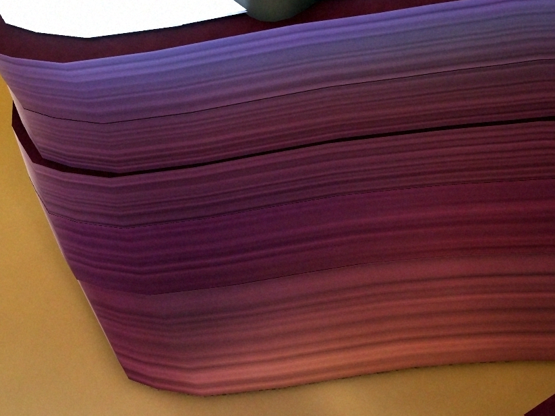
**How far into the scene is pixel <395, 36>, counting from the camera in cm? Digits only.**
53.0

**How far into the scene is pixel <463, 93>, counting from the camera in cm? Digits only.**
54.4

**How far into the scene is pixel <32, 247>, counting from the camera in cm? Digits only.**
65.8

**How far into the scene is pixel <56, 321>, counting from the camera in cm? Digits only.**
63.8

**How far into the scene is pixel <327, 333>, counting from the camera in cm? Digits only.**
59.6

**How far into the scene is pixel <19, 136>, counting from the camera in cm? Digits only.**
58.9

